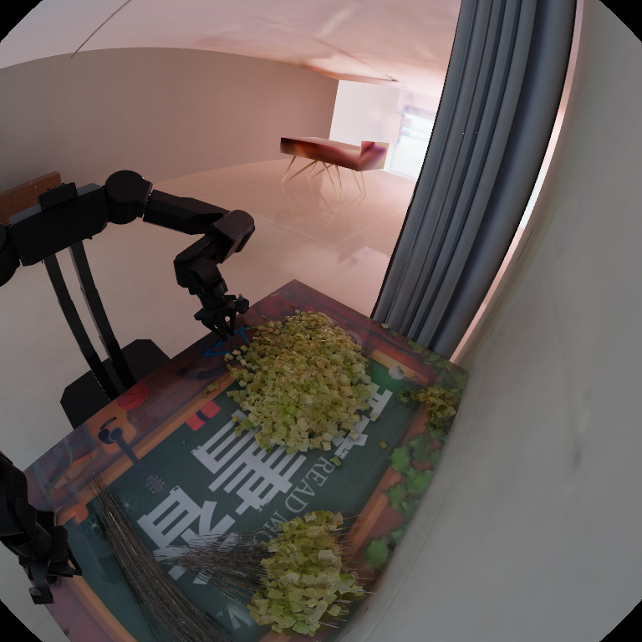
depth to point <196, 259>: 25.3 inches
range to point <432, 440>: 25.4 inches
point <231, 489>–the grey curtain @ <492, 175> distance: 41.2 inches
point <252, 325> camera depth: 34.0 inches
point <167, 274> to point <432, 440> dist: 93.1 inches
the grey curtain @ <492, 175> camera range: 27.2 inches
